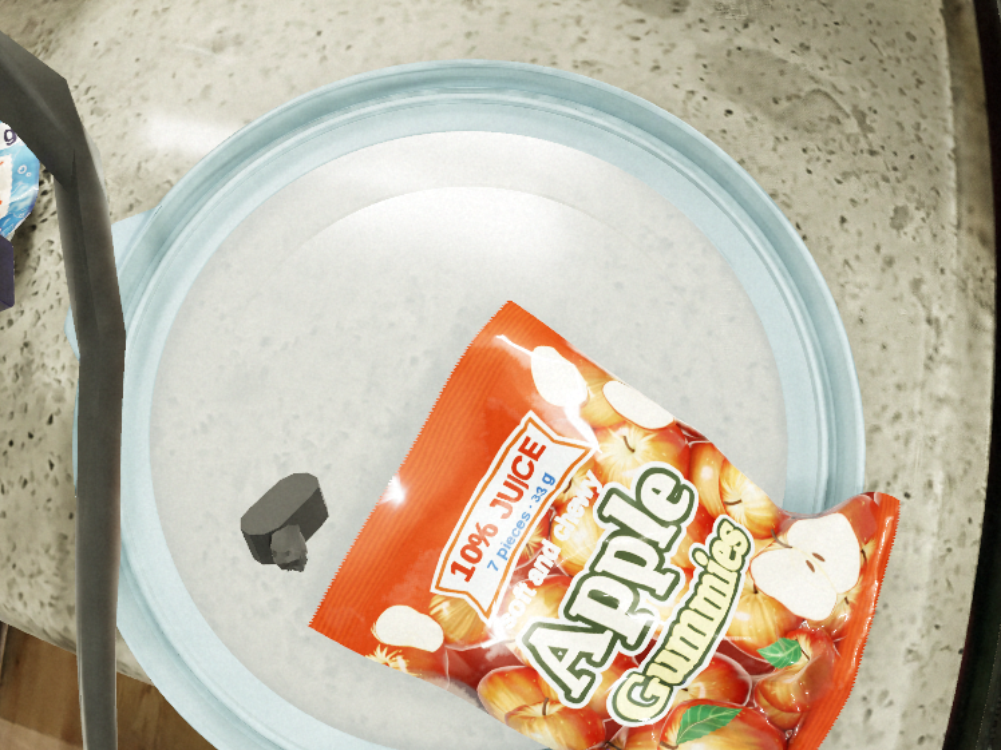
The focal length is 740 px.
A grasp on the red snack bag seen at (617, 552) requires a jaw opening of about 88 mm.
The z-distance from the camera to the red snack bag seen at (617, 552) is 177 mm.
